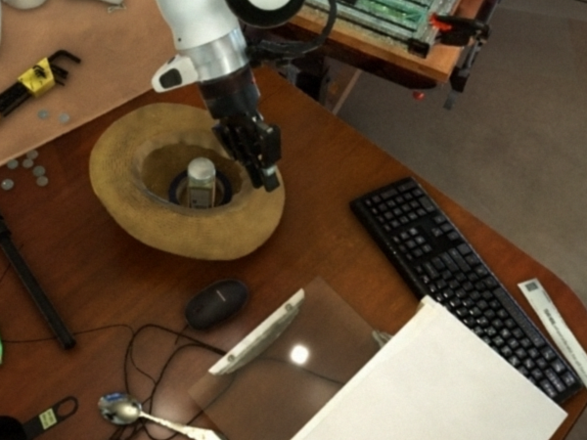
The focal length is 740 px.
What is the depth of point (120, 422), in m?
1.059
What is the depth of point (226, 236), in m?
1.166
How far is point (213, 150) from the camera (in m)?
1.285
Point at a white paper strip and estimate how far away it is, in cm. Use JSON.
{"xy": [564, 340], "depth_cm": 118.5}
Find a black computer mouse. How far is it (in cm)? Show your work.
Location: (212, 305)
Opposite edges: (198, 293), (216, 326)
Apparent size = √((216 − 198)² + (326 − 293)²) = 38 px
True size ≈ 5.8 cm
Depth = focal length × true size ÷ apparent size = 740 × 5.8 ÷ 38 = 112.9 cm
